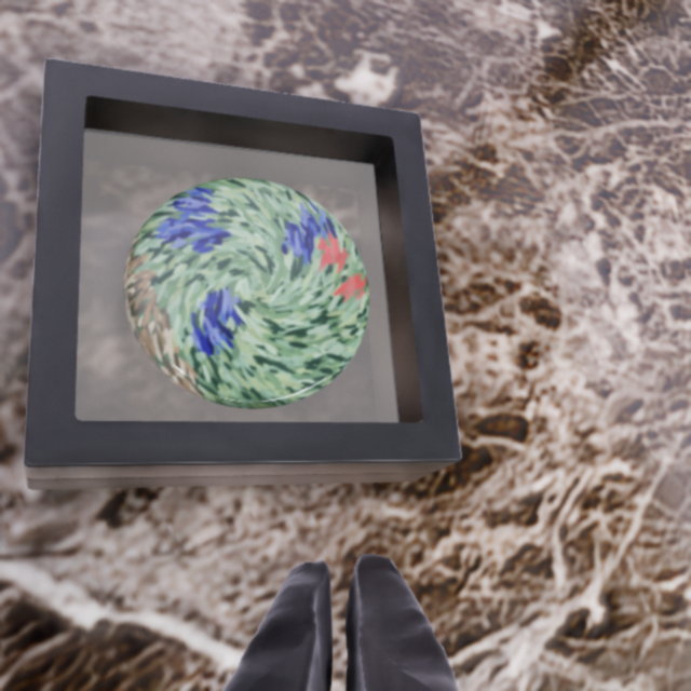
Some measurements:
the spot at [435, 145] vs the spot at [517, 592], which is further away spot at [435, 145]
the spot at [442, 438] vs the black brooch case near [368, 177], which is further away black brooch case near [368, 177]
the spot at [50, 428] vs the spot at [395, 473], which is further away spot at [395, 473]
